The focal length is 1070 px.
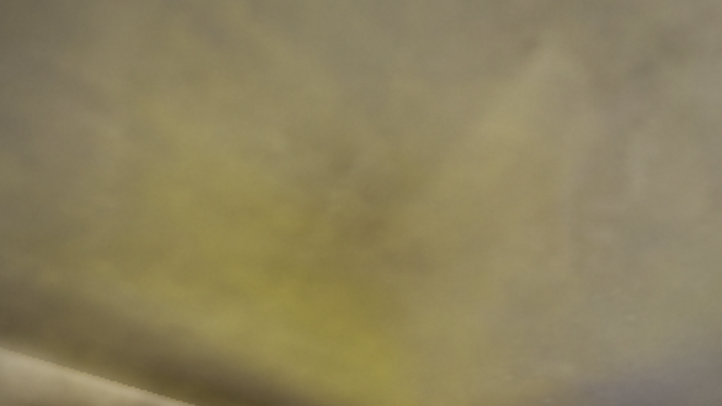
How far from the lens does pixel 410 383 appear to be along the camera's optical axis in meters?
0.332

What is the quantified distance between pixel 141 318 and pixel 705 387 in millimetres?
179

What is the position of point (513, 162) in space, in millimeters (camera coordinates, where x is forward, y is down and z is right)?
(261, -10, 37)

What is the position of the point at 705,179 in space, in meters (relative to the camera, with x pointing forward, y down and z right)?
(0.267, -0.006, 0.087)

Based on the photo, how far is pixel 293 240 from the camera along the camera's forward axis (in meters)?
0.280

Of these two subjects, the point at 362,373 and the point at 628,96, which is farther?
the point at 362,373

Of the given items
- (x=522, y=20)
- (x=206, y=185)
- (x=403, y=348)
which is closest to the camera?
(x=522, y=20)

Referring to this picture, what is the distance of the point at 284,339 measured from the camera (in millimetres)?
313

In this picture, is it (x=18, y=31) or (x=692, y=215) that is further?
(x=692, y=215)

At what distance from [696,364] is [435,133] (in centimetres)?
13.3

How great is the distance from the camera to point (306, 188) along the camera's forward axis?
0.266 m

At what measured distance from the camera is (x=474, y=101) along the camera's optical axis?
0.246m

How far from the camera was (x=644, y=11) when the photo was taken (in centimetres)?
22.8

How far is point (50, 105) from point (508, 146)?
0.346 feet

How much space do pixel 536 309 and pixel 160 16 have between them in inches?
5.46

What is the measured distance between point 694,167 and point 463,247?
0.206ft

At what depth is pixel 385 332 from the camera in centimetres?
31.1

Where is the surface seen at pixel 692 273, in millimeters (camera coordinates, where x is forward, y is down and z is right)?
(295, 20, 93)

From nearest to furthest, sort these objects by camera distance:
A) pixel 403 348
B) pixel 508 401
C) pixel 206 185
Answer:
pixel 206 185
pixel 403 348
pixel 508 401

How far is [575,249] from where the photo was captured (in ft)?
0.937

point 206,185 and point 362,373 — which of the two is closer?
point 206,185

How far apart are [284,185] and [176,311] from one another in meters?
0.060

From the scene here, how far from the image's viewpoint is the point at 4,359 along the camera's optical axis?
30.7cm
